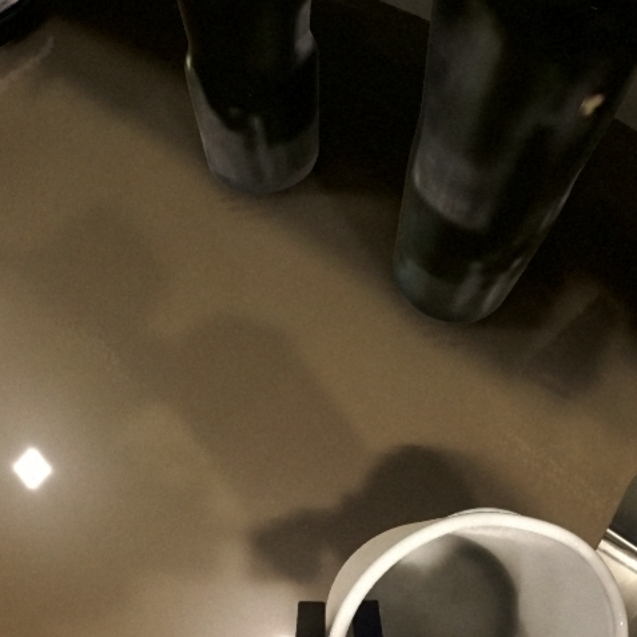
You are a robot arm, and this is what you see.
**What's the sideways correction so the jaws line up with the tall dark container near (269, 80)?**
Left by 4.4 cm

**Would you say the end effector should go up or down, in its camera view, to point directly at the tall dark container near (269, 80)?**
Up

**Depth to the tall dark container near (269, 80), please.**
32.3 cm

